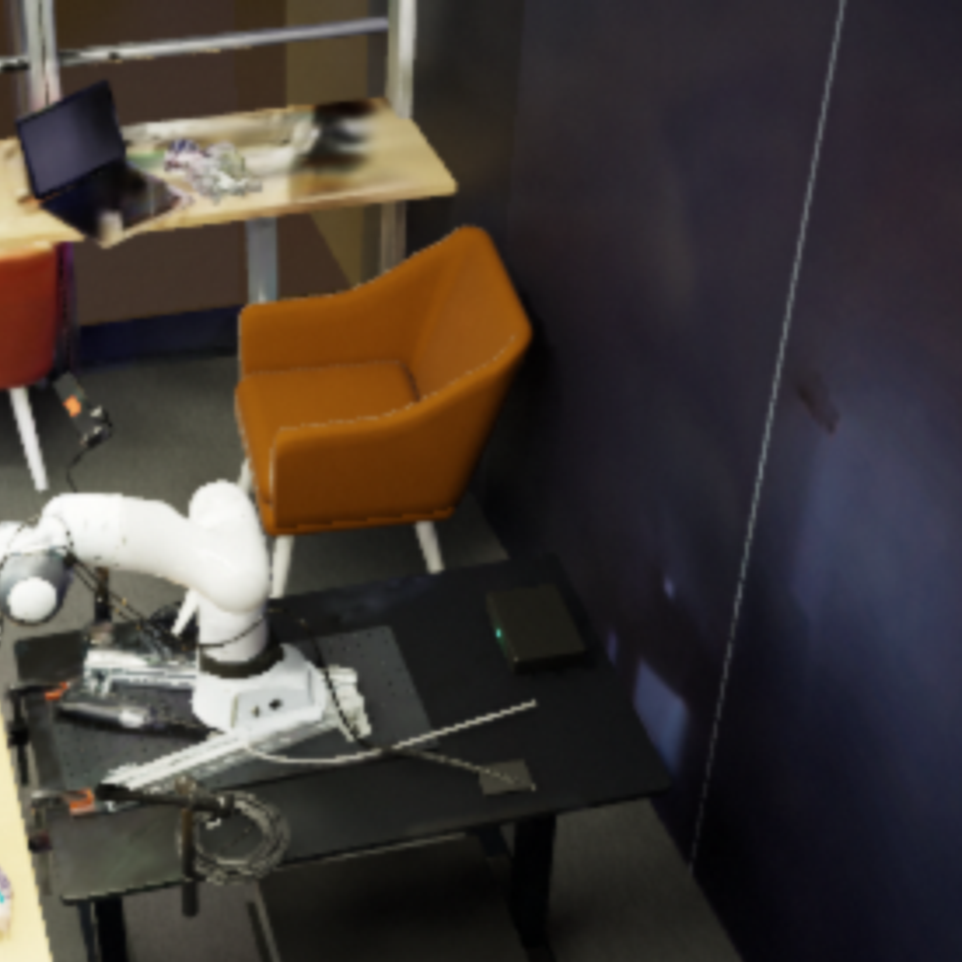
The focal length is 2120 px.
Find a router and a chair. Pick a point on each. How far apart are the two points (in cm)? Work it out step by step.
Router: pixel (533, 627), depth ≈ 367.3 cm
Chair: pixel (330, 404), depth ≈ 475.0 cm
Difference in the image plane ≈ 56.2 cm
Depth difference = 475.0 - 367.3 = 107.7 cm
Straight-line distance = √(difference in the image plane² + depth difference²) = √(56.2² + 107.7²) = 121.5 cm
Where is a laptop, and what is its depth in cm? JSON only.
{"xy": [99, 215], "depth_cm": 476.0}
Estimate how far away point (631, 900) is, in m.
4.22
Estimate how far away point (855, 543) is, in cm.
336.6
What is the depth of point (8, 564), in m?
3.13
